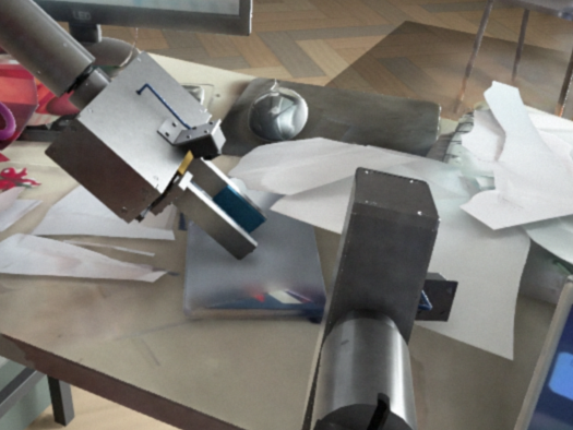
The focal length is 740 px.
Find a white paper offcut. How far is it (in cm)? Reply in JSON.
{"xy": [515, 141], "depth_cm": 76.9}
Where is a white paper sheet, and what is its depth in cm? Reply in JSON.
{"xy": [323, 157], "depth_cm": 71.8}
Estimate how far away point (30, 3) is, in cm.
56.6
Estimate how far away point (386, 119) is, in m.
0.898
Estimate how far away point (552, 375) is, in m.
0.478
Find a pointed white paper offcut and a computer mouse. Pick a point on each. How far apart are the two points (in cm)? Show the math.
Pointed white paper offcut: at (71, 257), depth ≈ 62.9 cm
Computer mouse: at (272, 109), depth ≈ 82.6 cm
Gap across the image ≈ 22.4 cm
Depth gap = 82.6 - 62.9 = 19.7 cm
Total distance = √(gap across the image² + depth gap²) = √(22.4² + 19.7²) = 29.8 cm
